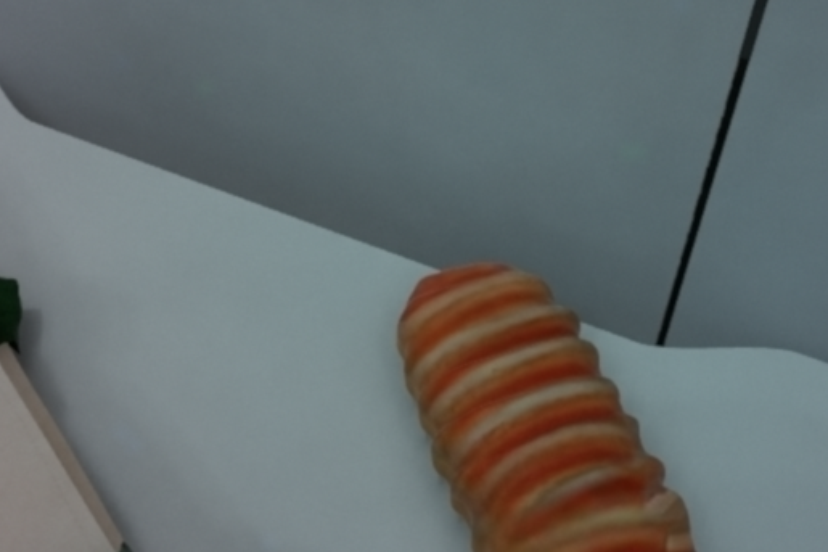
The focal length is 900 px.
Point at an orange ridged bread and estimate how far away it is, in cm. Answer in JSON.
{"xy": [597, 517], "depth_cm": 26.0}
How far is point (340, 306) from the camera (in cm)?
35.8
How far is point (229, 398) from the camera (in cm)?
32.0
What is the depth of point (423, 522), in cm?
29.3
